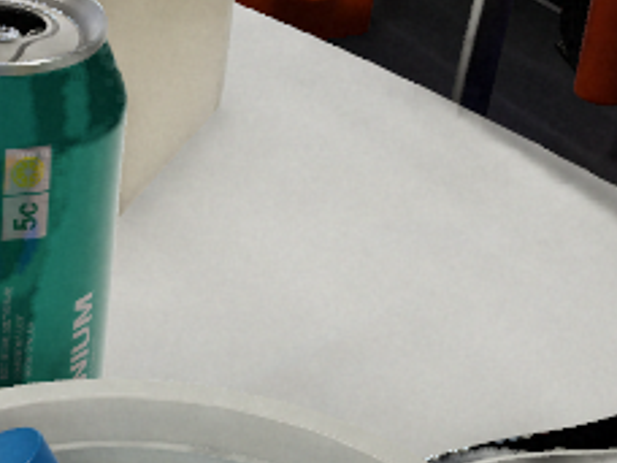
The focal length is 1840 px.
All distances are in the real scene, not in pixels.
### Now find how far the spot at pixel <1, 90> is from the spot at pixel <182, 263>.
About 18.8 centimetres

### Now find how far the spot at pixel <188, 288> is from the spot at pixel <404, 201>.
About 9.7 centimetres

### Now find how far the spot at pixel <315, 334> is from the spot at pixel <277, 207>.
About 7.5 centimetres

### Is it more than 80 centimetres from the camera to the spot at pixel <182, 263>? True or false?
False

